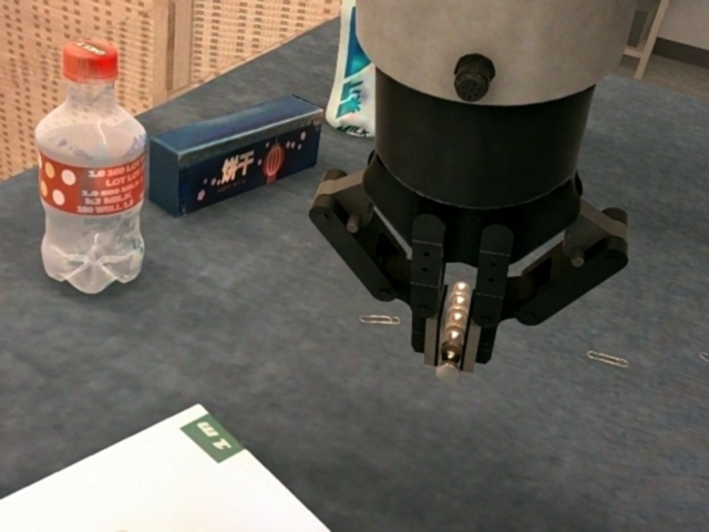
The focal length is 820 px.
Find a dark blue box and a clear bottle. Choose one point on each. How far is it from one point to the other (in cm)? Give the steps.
Dark blue box: pixel (243, 145), depth ≈ 63.4 cm
Clear bottle: pixel (108, 201), depth ≈ 48.0 cm
Gap across the image ≈ 8.0 cm
Depth gap = 63.4 - 48.0 = 15.4 cm
Straight-line distance = √(gap across the image² + depth gap²) = √(8.0² + 15.4²) = 17.4 cm
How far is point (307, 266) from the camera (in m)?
0.588
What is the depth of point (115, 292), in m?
0.528
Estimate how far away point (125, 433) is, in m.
0.428
